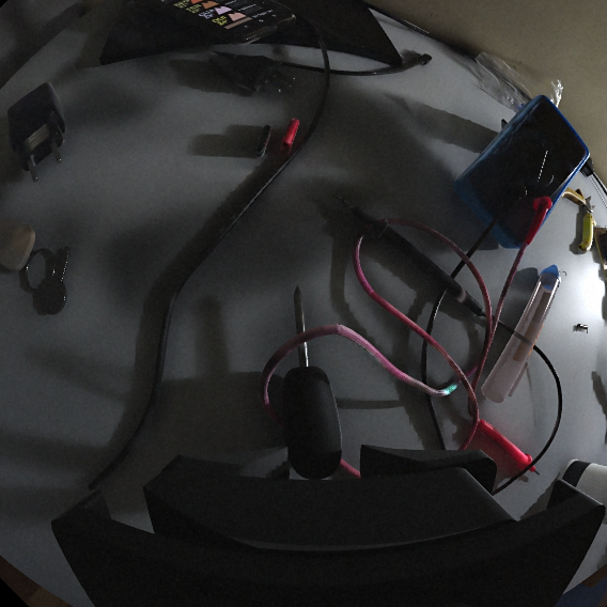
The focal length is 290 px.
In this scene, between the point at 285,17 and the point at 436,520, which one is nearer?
the point at 436,520

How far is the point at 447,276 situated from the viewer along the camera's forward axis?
0.157m

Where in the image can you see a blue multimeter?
[540,140]

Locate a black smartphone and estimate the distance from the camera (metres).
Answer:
[245, 25], 0.152 metres

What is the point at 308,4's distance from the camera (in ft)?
0.607

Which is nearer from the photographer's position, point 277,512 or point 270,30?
point 277,512

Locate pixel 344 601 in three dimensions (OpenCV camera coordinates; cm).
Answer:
(0.5, 4.1, 2.5)

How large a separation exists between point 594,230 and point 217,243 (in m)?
0.415

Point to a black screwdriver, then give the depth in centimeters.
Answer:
(309, 385), 11.9 centimeters

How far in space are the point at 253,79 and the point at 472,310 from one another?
8.08 inches

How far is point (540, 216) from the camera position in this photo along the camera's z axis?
0.463 ft

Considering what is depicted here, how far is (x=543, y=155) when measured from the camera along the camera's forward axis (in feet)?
0.449

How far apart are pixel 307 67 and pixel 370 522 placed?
25.5 centimetres

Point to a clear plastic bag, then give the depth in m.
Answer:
[516, 83], 0.215 m

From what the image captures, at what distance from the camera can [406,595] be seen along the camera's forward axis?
0.025 metres

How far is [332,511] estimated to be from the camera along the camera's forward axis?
4.5 cm

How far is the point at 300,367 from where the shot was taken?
0.419ft

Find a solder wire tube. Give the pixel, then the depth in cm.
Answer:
(502,370), 15.0 cm

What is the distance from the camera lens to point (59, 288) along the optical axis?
0.397 ft

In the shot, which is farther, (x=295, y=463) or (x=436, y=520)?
(x=295, y=463)

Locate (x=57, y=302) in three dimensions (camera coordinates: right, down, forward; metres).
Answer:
(-0.133, 0.001, 0.120)
